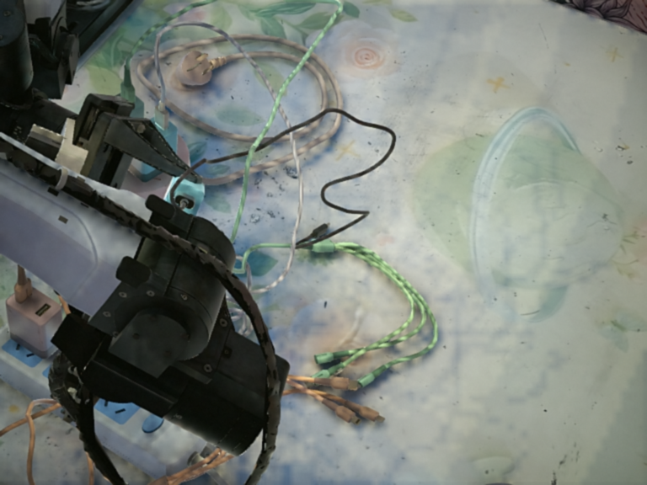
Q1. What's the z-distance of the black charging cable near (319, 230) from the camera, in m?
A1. 1.37

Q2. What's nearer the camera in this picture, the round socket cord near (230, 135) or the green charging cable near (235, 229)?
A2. green charging cable

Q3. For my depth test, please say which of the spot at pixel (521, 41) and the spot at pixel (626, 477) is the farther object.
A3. spot at pixel (521, 41)

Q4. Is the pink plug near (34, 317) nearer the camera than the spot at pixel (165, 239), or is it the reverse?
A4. spot at pixel (165, 239)

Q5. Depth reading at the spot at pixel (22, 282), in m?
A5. 1.20

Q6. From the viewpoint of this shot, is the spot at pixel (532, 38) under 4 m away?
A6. Yes

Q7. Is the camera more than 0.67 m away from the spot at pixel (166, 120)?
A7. Yes

